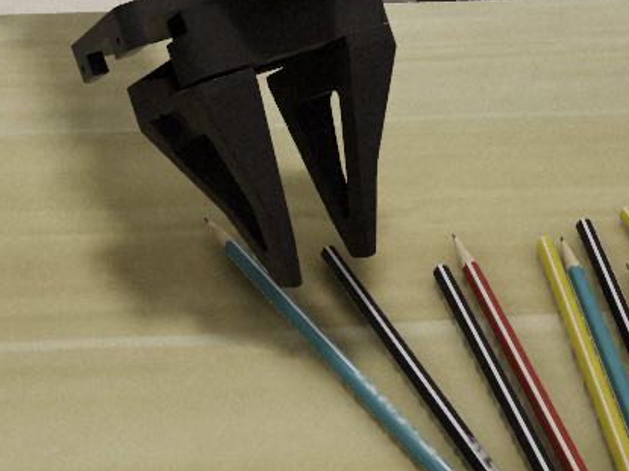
* **far object the teal pencil located at (234, 252) vs point (143, 9):** The teal pencil located at (234, 252)
* **point (93, 321) / the teal pencil located at (234, 252) distance:** 6 cm
* **3D distance between point (106, 294) and point (231, 288):** 5 cm
* **point (329, 464) to point (143, 9) straight line:** 15 cm
* **point (444, 59) → point (514, 184) length:** 12 cm
* **viewer distance to point (93, 321):** 40 cm
